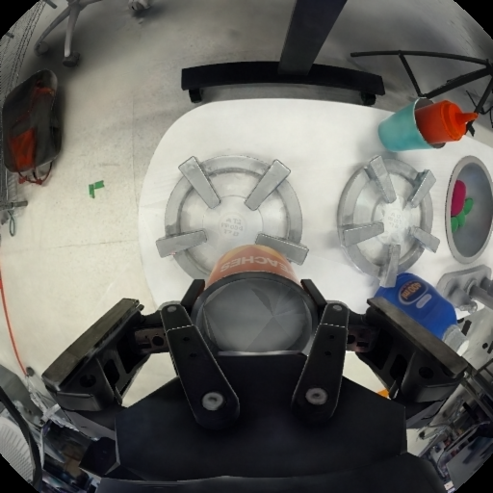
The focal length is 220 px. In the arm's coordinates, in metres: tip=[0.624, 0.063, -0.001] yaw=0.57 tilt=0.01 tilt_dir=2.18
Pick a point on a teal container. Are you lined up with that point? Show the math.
Teal container: at (389, 130)
Going straight down, the gripper lands at: (251, 283)
Error right in the picture ~ 0.135 m
Error up in the picture ~ 0.134 m
Picture right, in the arm's axes = (cos(yaw), sin(yaw)) = (cos(0.57), sin(0.57)) = (0.842, 0.540)
Picture up, in the arm's axes = (-sin(yaw), cos(yaw)) = (-0.540, 0.842)
Move = error right * picture right + error up * picture up = 0.135 * (0.842, 0.540) + 0.134 * (-0.540, 0.842) = (0.041, 0.186) m
Target = tip + move = (0.624, 0.063) + (0.041, 0.186) = (0.665, 0.249) m
Distance to move = sqrt(0.041**2 + 0.186**2) = 0.190 m
Lined up (within 0.02 m)? 0.190 >= 0.02, so no
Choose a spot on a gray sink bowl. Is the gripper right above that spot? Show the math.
Gray sink bowl: at (469, 238)
Going straight down, the gripper lands at: (251, 283)
Error right in the picture ~ 0.378 m
Error up in the picture ~ 0.021 m
Picture right, in the arm's axes = (cos(yaw), sin(yaw)) = (cos(0.57), sin(0.57)) = (0.842, 0.540)
Picture up, in the arm's axes = (-sin(yaw), cos(yaw)) = (-0.540, 0.842)
Move = error right * picture right + error up * picture up = 0.378 * (0.842, 0.540) + 0.021 * (-0.540, 0.842) = (0.307, 0.222) m
Target = tip + move = (0.624, 0.063) + (0.307, 0.222) = (0.931, 0.285) m
Distance to move = sqrt(0.307**2 + 0.222**2) = 0.379 m
Lined up (within 0.02 m)? 0.379 >= 0.02, so no
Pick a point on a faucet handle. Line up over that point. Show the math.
Faucet handle: at (461, 302)
Going straight down, the gripper lands at: (251, 283)
Error right in the picture ~ 0.287 m
Error up in the picture ~ -0.054 m
Picture right, in the arm's axes = (cos(yaw), sin(yaw)) = (cos(0.57), sin(0.57)) = (0.842, 0.540)
Picture up, in the arm's axes = (-sin(yaw), cos(yaw)) = (-0.540, 0.842)
Move = error right * picture right + error up * picture up = 0.287 * (0.842, 0.540) + (-0.054) * (-0.540, 0.842) = (0.271, 0.110) m
Target = tip + move = (0.624, 0.063) + (0.271, 0.110) = (0.895, 0.173) m
Distance to move = sqrt(0.271**2 + 0.110**2) = 0.292 m
Lined up before the move (within 0.02 m)? 0.292 >= 0.02, so no
